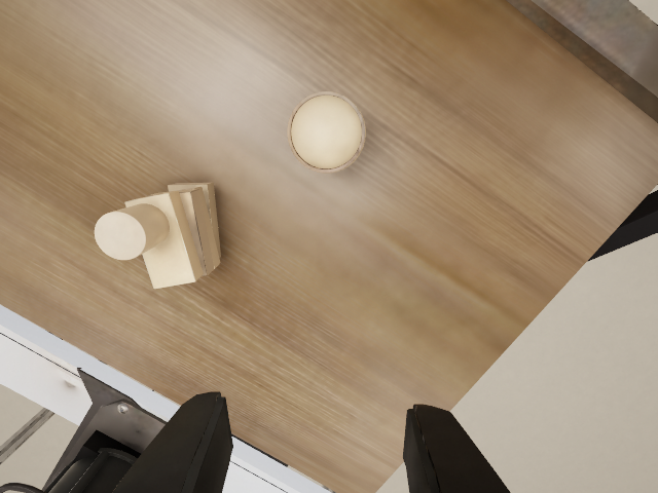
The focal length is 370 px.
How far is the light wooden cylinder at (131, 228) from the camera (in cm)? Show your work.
Actual size ~ 2.7 cm
Endpoints: (124, 208), (140, 254)
Size in pixels = sqrt((140 - 124)**2 + (254 - 208)**2) = 49 px
Depth = focal length * actual size / size in pixels = 370 * 2.7 / 49 = 20.4 cm
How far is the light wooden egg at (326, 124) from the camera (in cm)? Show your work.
Actual size ~ 4.0 cm
Endpoints: (326, 95), (326, 168)
Size in pixels = 168 - 95 = 73 px
Depth = focal length * actual size / size in pixels = 370 * 4.0 / 73 = 20.3 cm
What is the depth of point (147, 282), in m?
0.312
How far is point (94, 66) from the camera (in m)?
0.269
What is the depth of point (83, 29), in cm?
26.3
